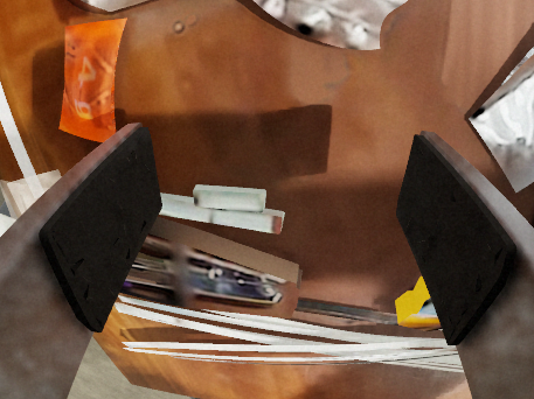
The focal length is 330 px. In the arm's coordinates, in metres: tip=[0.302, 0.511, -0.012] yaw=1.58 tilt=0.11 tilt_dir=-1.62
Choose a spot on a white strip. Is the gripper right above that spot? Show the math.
White strip: at (19, 154)
Spot straight below the gripper: (293, 123)
Offset right in the image ≈ -0.137 m
Offset up in the image ≈ -0.011 m
Image right, in the arm's axes = (cos(yaw), sin(yaw)) = (cos(1.58), sin(1.58)) = (-0.009, 1.000)
Image up, in the arm's axes = (-sin(yaw), cos(yaw)) = (-1.000, -0.009)
Move = offset right × image right + offset up × image up = -0.137 × (-0.009, 1.000) + (-0.011) × (-1.000, -0.009) = (0.012, -0.137) m
Target = tip + move = (0.302, 0.511) + (0.012, -0.137) = (0.314, 0.374) m
Distance to move = √(0.012² + (-0.137)²) = 0.138 m
Lined up (within 0.02 m)? 0.138 ≥ 0.02, so no
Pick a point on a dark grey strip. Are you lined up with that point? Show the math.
Dark grey strip: at (344, 314)
Spot straight below the gripper: (293, 123)
Offset right in the image ≈ 0.032 m
Offset up in the image ≈ -0.093 m
Image right, in the arm's axes = (cos(yaw), sin(yaw)) = (cos(1.58), sin(1.58)) = (-0.009, 1.000)
Image up, in the arm's axes = (-sin(yaw), cos(yaw)) = (-1.000, -0.009)
Move = offset right × image right + offset up × image up = 0.032 × (-0.009, 1.000) + (-0.093) × (-1.000, -0.009) = (0.093, 0.033) m
Target = tip + move = (0.302, 0.511) + (0.093, 0.033) = (0.395, 0.544) m
Distance to move = √(0.093² + 0.033²) = 0.099 m
Lined up (within 0.02 m)? 0.099 ≥ 0.02, so no
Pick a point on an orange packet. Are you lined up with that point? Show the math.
Orange packet: at (85, 47)
Spot straight below the gripper: (293, 123)
Offset right in the image ≈ -0.076 m
Offset up in the image ≈ 0.033 m
Image right, in the arm's axes = (cos(yaw), sin(yaw)) = (cos(1.58), sin(1.58)) = (-0.009, 1.000)
Image up, in the arm's axes = (-sin(yaw), cos(yaw)) = (-1.000, -0.009)
Move = offset right × image right + offset up × image up = -0.076 × (-0.009, 1.000) + 0.033 × (-1.000, -0.009) = (-0.032, -0.076) m
Target = tip + move = (0.302, 0.511) + (-0.032, -0.076) = (0.270, 0.435) m
Distance to move = √((-0.032)² + (-0.076)²) = 0.082 m
Lined up (within 0.02 m)? 0.082 ≥ 0.02, so no
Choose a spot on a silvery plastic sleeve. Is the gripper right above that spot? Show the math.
Silvery plastic sleeve: at (521, 140)
Spot straight below the gripper: (293, 123)
Offset right in the image ≈ 0.085 m
Offset up in the image ≈ 0.009 m, after correcting for the viewing angle (in raw pixels, the point is below the landing spot)
Image right, in the arm's axes = (cos(yaw), sin(yaw)) = (cos(1.58), sin(1.58)) = (-0.009, 1.000)
Image up, in the arm's axes = (-sin(yaw), cos(yaw)) = (-1.000, -0.009)
Move = offset right × image right + offset up × image up = 0.085 × (-0.009, 1.000) + 0.009 × (-1.000, -0.009) = (-0.010, 0.085) m
Target = tip + move = (0.302, 0.511) + (-0.010, 0.085) = (0.292, 0.596) m
Distance to move = √((-0.010)² + 0.085²) = 0.086 m
Lined up (within 0.02 m)? 0.086 ≥ 0.02, so no
